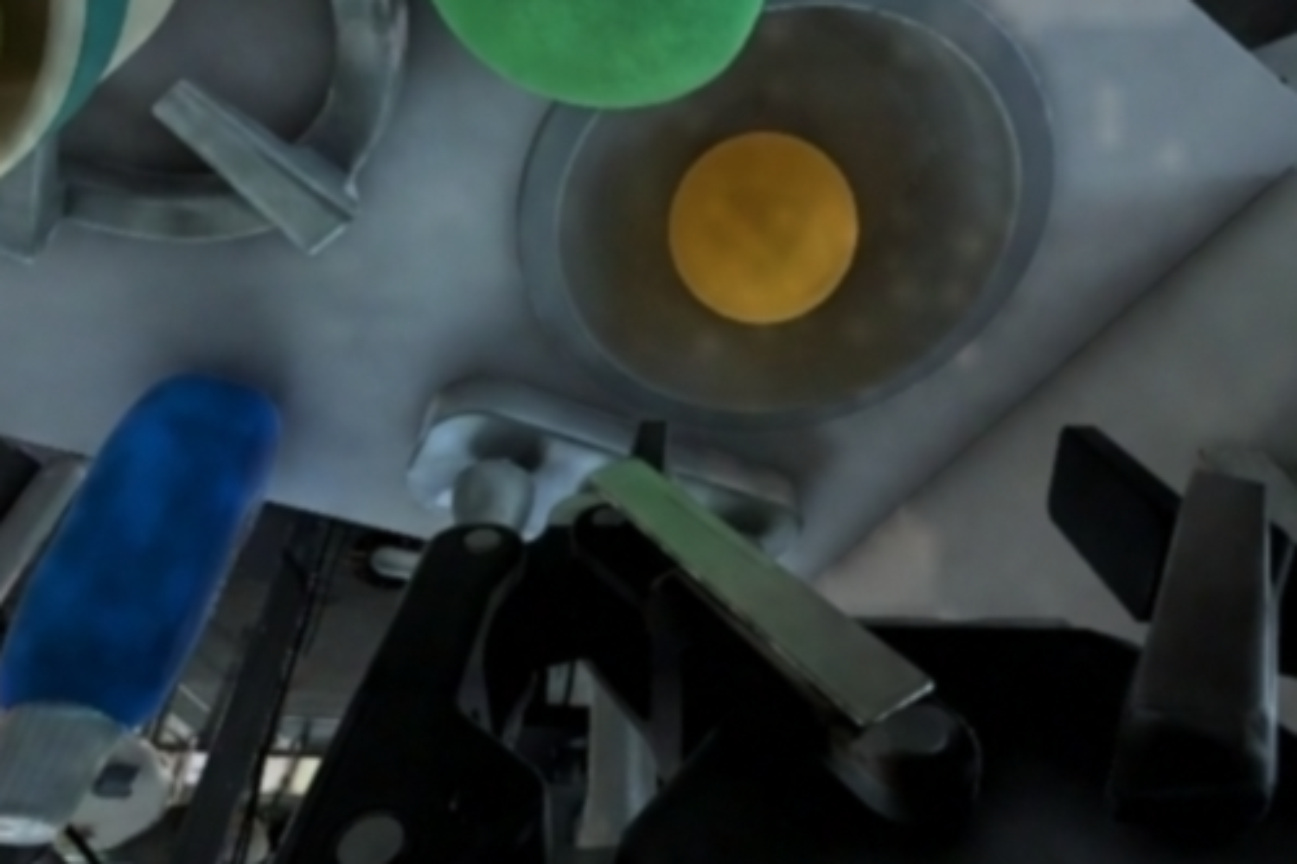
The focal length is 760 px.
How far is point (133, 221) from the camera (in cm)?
20.0
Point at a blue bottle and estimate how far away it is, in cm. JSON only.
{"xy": [102, 577], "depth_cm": 19.4}
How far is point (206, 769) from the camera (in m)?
1.464
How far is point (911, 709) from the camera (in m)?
0.073
